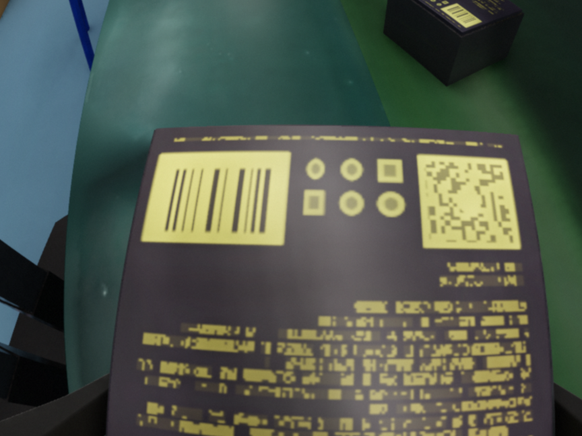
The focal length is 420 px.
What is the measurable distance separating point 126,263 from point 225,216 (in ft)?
0.08

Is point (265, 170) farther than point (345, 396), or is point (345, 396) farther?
point (265, 170)

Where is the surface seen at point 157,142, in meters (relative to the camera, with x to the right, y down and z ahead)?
(-0.033, -0.018, 0.100)

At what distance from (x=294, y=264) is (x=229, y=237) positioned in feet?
0.05

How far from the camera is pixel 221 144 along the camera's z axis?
0.10m

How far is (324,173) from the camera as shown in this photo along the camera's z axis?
0.300 ft

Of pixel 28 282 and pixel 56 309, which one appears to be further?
pixel 56 309

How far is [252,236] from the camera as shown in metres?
0.09

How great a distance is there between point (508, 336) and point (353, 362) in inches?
1.23

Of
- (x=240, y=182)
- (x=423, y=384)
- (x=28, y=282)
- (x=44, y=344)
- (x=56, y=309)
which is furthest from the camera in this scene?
(x=44, y=344)

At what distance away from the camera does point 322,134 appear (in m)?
0.10

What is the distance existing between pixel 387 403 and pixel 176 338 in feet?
0.14

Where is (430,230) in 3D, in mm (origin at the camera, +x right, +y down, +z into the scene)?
(29, 2, 84)

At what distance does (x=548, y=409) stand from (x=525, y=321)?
0.062 feet

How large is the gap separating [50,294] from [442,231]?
17.10 inches

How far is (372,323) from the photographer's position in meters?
0.08

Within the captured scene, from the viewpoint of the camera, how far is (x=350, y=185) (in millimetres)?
90

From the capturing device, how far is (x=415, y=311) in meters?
0.08

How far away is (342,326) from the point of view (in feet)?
0.26

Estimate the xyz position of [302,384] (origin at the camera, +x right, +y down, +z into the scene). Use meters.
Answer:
(0.002, 0.031, 0.074)

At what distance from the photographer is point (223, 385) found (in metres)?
0.07

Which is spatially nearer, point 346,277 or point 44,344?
point 346,277

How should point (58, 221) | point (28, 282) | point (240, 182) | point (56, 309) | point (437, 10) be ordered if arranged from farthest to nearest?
point (58, 221) > point (56, 309) > point (28, 282) > point (437, 10) > point (240, 182)
